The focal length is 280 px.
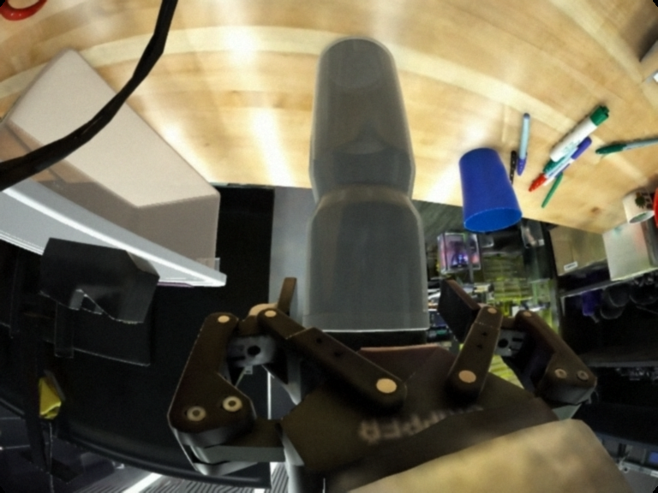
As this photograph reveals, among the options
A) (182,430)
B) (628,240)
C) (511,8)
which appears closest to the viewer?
(182,430)

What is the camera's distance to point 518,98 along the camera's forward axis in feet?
0.74

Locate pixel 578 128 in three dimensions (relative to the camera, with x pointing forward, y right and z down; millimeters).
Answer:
(232, 316, -149)

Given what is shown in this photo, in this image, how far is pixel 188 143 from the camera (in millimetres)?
323

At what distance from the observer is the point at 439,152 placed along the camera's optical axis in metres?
0.34

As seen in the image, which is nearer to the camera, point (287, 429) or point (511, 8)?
point (287, 429)

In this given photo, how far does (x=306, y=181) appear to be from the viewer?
43.1 centimetres

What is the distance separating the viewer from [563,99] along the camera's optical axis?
0.21 meters

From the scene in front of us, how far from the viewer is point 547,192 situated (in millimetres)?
408

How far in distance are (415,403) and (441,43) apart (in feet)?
0.85

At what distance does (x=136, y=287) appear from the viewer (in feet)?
0.74

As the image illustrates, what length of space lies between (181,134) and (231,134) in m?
0.07

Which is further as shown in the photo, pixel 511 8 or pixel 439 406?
pixel 511 8

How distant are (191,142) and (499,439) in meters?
0.40

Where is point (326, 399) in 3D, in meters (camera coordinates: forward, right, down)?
(0.071, -0.001, 0.043)

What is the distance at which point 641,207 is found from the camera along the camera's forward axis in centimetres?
31.8

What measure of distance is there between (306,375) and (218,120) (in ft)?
0.99
